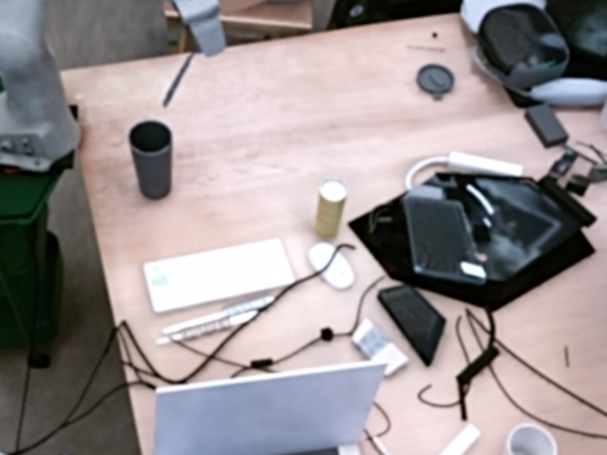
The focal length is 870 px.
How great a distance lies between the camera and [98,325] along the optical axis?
2444 millimetres

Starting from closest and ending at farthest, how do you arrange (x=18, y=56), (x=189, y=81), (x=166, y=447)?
1. (x=166, y=447)
2. (x=18, y=56)
3. (x=189, y=81)

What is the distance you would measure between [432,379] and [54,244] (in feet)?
4.157

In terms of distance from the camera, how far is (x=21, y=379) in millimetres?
2325

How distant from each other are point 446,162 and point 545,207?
241 millimetres

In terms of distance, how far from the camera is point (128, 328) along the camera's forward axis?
5.269 feet

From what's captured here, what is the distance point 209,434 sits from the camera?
1.389m

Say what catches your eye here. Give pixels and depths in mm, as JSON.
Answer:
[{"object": "small white box", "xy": [368, 345], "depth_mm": 1619}, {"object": "white keyboard", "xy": [191, 281], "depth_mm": 1681}]

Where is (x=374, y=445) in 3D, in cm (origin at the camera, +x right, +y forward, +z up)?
(12.6, 151.2, -38.8)

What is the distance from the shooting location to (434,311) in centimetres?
166.7

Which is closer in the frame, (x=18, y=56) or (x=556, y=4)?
(x=18, y=56)

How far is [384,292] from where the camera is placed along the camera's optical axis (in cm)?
168.3

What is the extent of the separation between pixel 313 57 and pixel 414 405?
89.2 centimetres

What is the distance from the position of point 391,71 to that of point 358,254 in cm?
52.3

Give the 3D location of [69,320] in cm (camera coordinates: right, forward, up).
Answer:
(-66.8, 244.5, -26.5)

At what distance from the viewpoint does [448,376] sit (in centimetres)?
161.7

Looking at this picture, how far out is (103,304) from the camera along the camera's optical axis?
2.485 m

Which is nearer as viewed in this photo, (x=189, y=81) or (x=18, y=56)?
(x=18, y=56)
